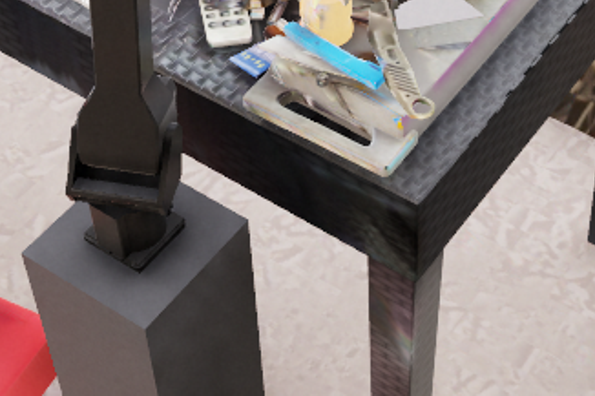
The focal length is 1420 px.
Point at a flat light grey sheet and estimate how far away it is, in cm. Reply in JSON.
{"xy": [444, 10], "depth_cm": 136.0}
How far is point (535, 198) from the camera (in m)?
2.195
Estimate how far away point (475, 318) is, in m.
2.037
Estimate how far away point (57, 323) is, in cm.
129.7
